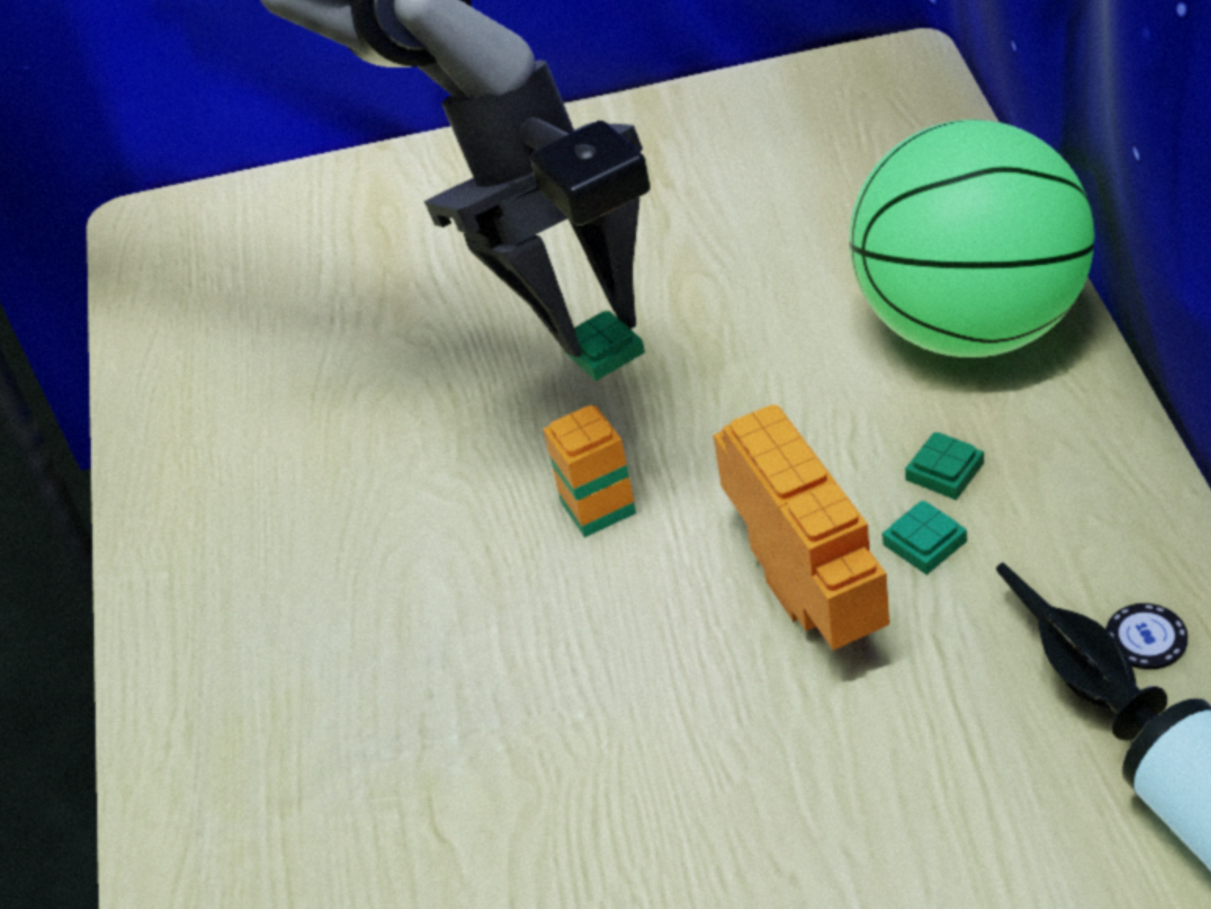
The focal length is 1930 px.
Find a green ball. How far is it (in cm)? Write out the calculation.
Pixel: (932, 242)
Opposite edges: (849, 238), (1093, 238)
Size in the image = 1093 - 849 = 244 px
Actual size ≈ 13.4 cm
Distance from the camera = focal length * actual size / size in the image = 1930 * 13.4 / 244 = 106.0 cm
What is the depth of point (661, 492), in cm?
106.8
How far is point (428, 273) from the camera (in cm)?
123.6
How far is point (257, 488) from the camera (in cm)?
110.4
